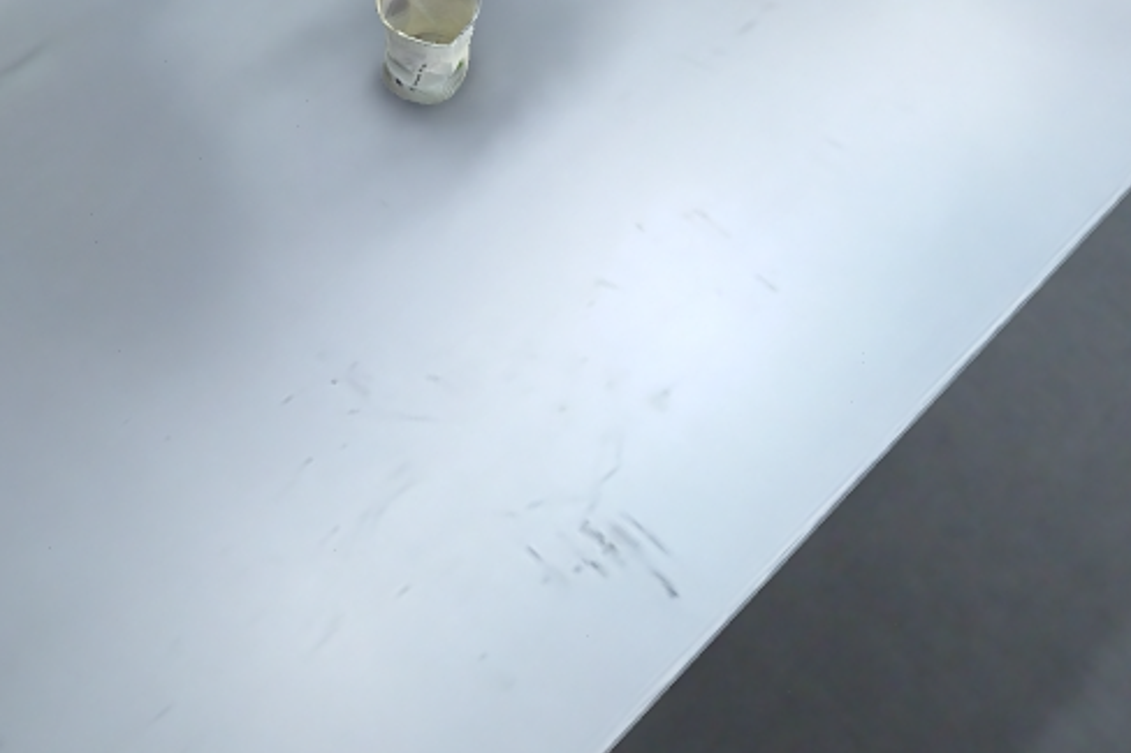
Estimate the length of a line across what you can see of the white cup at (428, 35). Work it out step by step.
Real size ≈ 5.5 cm
Endpoints: (385, 35), (469, 35)
Apparent size = 469 - 385 = 84 px
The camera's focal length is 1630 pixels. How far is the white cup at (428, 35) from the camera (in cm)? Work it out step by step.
Depth = focal length · real size / apparent size = 1630 · 5.5 / 84 = 106.7 cm
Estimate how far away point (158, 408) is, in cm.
99.7
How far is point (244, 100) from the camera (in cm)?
110.9
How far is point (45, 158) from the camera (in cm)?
107.4
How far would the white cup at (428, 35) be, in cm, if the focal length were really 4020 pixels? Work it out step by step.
Depth = focal length · real size / apparent size = 4020 · 5.5 / 84 = 263.2 cm
